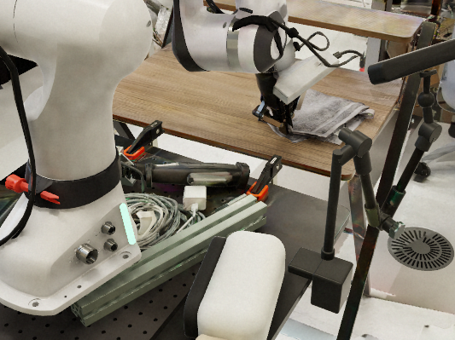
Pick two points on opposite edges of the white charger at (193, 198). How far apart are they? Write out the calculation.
Actual size: about 3.7 cm
Edges: (183, 198), (206, 198)
Apparent size = 206 - 183 = 23 px
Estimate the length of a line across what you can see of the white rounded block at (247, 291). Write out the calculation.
Actual size: about 11.5 cm
Edges: (195, 277), (277, 299)
Apparent size = sqrt((277 - 195)^2 + (299 - 277)^2) = 85 px
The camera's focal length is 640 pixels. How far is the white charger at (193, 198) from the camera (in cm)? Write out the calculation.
Depth = focal length * actual size / apparent size = 640 * 3.7 / 23 = 103.0 cm
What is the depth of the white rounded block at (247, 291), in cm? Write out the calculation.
Depth = focal length * actual size / apparent size = 640 * 11.5 / 85 = 86.6 cm
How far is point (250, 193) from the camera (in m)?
1.11
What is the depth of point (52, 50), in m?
0.69
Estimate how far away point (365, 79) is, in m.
1.55
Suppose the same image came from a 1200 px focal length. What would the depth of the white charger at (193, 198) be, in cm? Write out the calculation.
Depth = focal length * actual size / apparent size = 1200 * 3.7 / 23 = 193.0 cm
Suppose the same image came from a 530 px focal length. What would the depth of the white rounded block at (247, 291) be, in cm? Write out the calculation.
Depth = focal length * actual size / apparent size = 530 * 11.5 / 85 = 71.7 cm
